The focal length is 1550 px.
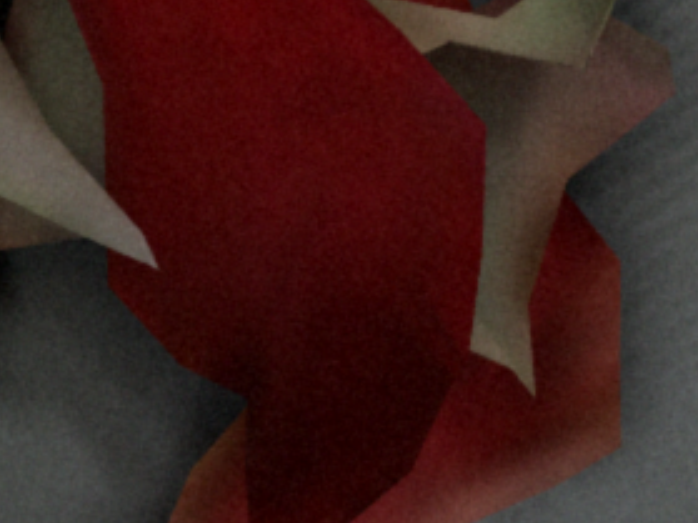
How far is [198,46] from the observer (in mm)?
160

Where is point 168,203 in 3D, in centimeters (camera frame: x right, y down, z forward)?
(-1.9, -0.6, 16.5)

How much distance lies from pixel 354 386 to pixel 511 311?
0.081ft

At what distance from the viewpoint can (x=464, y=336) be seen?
15.1 cm

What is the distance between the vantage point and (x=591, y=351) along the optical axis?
6.95 inches

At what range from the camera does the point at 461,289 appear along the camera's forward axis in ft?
0.501

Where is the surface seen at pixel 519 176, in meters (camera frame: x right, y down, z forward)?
(0.019, -0.009, 0.171)

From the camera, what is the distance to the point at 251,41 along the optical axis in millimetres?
161

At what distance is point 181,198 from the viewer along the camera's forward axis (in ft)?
0.538

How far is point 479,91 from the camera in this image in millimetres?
170

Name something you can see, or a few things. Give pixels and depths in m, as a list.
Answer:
- leather offcut [354, 306]: 0.153 m

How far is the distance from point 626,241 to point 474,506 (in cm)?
3.6

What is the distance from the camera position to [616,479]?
0.602 ft
